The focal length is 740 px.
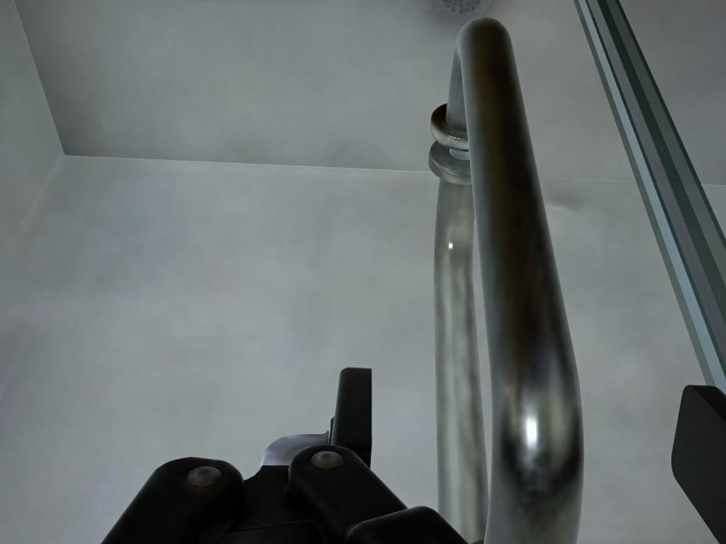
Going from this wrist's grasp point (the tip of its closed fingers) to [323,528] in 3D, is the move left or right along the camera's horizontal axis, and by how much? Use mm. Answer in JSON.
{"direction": "left", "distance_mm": 41}

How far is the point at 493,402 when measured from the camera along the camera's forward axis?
0.15 metres

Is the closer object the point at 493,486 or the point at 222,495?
the point at 222,495

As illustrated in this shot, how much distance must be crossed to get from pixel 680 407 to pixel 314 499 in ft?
0.30

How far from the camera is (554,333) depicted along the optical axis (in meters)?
0.16

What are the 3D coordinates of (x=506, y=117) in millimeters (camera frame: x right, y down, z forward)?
(42, -45, 215)

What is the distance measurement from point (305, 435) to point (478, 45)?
0.16m

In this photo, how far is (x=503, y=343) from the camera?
157 mm

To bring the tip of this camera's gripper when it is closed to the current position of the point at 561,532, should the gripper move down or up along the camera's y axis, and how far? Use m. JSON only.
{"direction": "down", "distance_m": 0.021}

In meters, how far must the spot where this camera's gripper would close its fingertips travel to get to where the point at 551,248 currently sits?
0.04

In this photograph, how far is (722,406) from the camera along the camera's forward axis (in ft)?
0.48

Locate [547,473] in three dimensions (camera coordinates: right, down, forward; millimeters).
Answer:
(36, 39, 142)

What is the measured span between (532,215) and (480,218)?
14mm

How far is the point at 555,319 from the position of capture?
160 mm

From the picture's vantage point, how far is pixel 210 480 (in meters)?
0.11

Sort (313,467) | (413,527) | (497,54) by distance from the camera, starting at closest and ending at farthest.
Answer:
(413,527), (313,467), (497,54)

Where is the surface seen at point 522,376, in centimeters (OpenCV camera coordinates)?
(3.2, 2.1, 15.0)

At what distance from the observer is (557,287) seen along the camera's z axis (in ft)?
0.56

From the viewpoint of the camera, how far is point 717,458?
142 millimetres

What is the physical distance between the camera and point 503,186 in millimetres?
192

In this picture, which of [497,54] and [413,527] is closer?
[413,527]

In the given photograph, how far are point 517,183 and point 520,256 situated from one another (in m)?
0.03

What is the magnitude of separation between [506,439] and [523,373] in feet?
0.04

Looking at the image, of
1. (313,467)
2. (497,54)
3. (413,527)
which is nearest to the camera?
(413,527)

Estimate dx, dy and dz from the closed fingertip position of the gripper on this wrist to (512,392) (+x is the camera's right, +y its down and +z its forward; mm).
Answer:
(-5, -6, -19)
